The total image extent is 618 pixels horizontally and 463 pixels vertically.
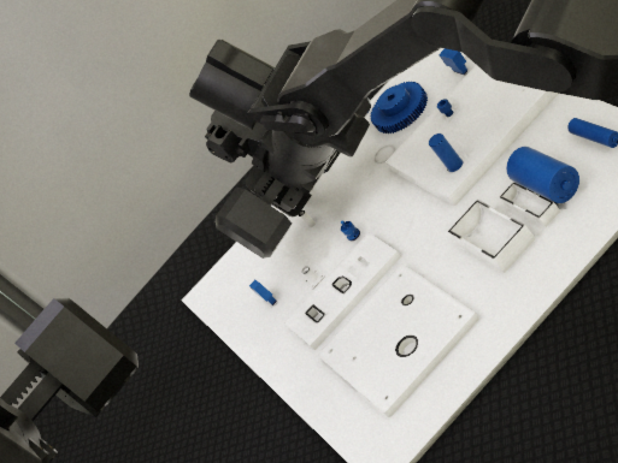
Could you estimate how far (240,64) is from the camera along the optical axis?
1.002 m

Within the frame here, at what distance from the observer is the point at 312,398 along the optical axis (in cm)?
104.0

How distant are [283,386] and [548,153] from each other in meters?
0.313

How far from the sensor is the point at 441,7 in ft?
2.584

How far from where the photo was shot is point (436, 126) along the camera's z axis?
45.36 inches

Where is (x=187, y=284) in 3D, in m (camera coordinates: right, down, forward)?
(-0.127, 0.055, 1.262)

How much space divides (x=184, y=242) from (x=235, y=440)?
11.94 inches

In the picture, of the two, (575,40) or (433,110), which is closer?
(575,40)

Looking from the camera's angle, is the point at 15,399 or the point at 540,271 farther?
the point at 540,271

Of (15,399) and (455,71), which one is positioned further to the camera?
(455,71)

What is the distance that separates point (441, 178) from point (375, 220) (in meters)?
0.080

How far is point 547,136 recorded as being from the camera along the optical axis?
107.4 centimetres

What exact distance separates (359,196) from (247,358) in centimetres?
19.4

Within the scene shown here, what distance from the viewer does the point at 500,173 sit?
108.0cm

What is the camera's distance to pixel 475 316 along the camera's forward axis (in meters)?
0.982

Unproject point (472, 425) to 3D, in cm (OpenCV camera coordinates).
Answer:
(12.7, 15.0, 93.0)

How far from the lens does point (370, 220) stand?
1.144 meters
